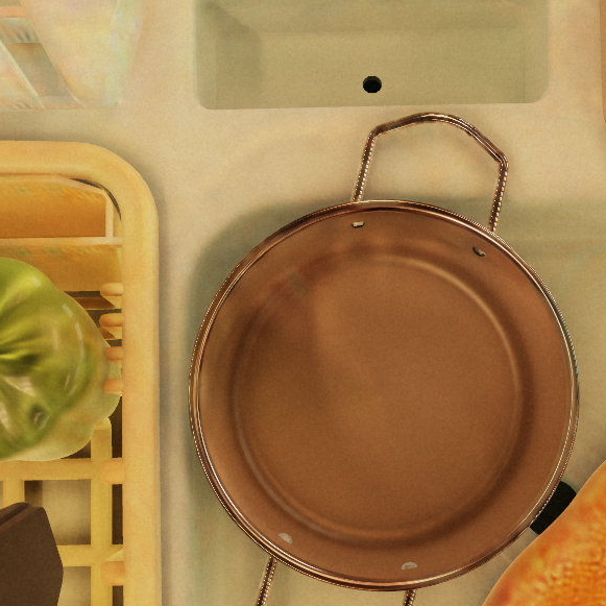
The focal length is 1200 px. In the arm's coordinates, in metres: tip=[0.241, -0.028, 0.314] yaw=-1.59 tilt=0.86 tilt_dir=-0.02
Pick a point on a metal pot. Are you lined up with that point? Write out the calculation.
Metal pot: pixel (333, 400)
Going straight down, the gripper lands at: (377, 463)
Error right in the picture ~ -0.013 m
Error up in the picture ~ 0.019 m
Picture right, in the arm's axes = (cos(yaw), sin(yaw)) = (cos(-1.59), sin(-1.59)) = (-0.019, -1.000)
Picture up, in the arm's axes = (-sin(yaw), cos(yaw)) = (1.000, -0.019)
Move = error right * picture right + error up * picture up = -0.013 * (-0.019, -1.000) + 0.019 * (1.000, -0.019) = (0.019, 0.013) m
New position = tip + move = (0.241, -0.028) + (0.019, 0.013) = (0.260, -0.015) m
Length of the move = sqrt(0.019**2 + 0.013**2) = 0.023 m
Lined up (within 0.02 m)? 0.023 >= 0.02, so no
